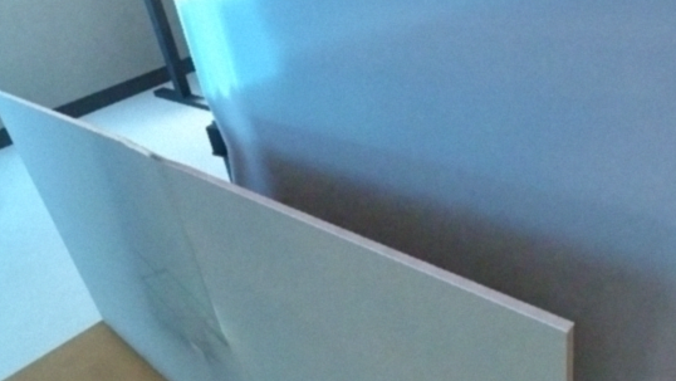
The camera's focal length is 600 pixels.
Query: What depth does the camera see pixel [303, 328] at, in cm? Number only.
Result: 31.6
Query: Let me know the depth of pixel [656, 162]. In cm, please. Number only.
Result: 17.2
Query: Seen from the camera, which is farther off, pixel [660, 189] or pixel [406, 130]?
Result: pixel [406, 130]
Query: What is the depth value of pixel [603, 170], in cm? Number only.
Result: 18.6
